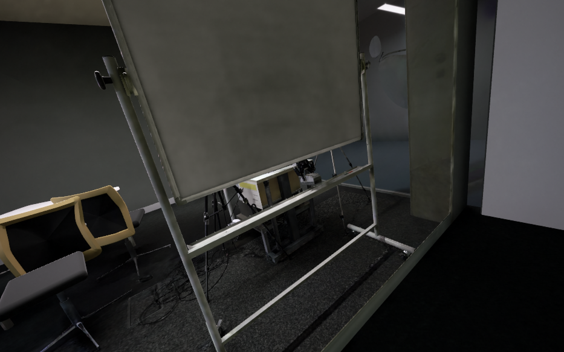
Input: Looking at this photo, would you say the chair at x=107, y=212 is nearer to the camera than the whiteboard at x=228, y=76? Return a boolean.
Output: false
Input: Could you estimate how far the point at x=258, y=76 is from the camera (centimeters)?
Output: 90.0cm
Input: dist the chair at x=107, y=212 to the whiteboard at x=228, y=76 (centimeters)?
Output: 173.3cm
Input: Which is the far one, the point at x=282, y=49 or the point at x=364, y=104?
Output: the point at x=364, y=104
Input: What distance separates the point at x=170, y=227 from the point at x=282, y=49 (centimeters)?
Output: 88.6cm
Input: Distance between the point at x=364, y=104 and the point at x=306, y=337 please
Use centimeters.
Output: 139.4cm
